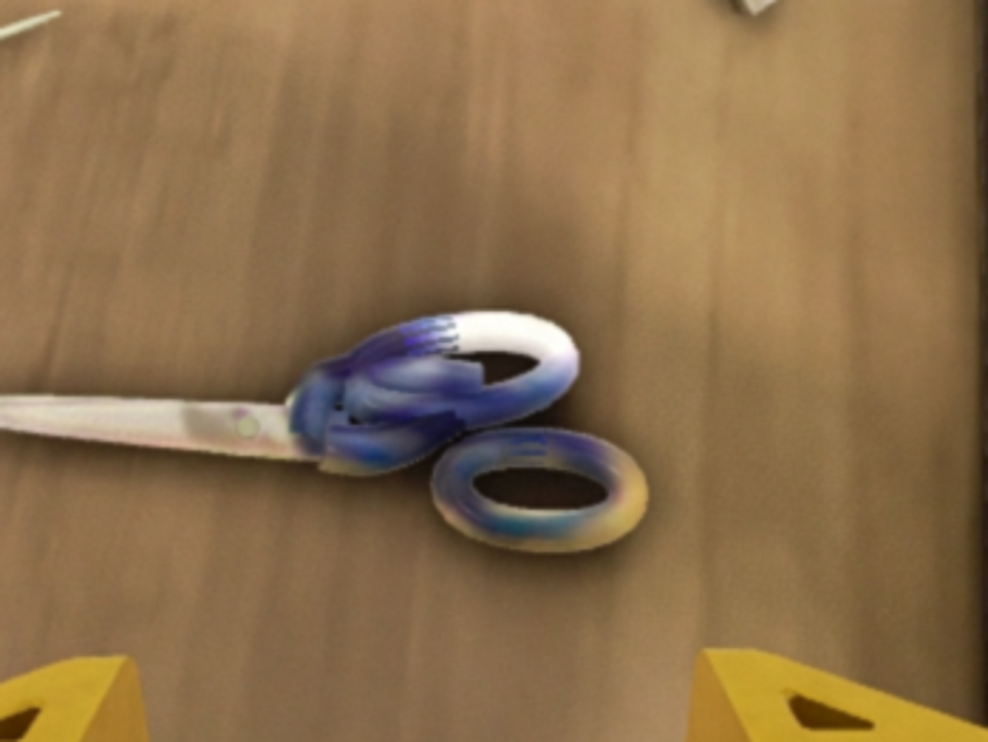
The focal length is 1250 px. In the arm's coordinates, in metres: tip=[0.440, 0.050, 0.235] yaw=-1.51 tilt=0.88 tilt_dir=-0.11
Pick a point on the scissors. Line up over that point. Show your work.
Scissors: at (375, 378)
Where the gripper would land: (256, 721)
Gap right in the picture: about 0.020 m
Gap up in the picture: about 0.066 m
Picture right, in the arm's axes = (cos(yaw), sin(yaw)) = (cos(-1.51), sin(-1.51)) = (0.061, -0.998)
Picture up, in the arm's axes = (-sin(yaw), cos(yaw)) = (0.998, 0.061)
Move = gap right * picture right + gap up * picture up = 0.020 * (0.061, -0.998) + 0.066 * (0.998, 0.061) = (0.067, -0.016) m
New position = tip + move = (0.440, 0.050) + (0.067, -0.016) = (0.507, 0.034) m
Distance to move = sqrt(0.067^2 + (-0.016)^2) = 0.069 m
Lined up before moving (within 0.02 m)? 0.069 >= 0.02, so no
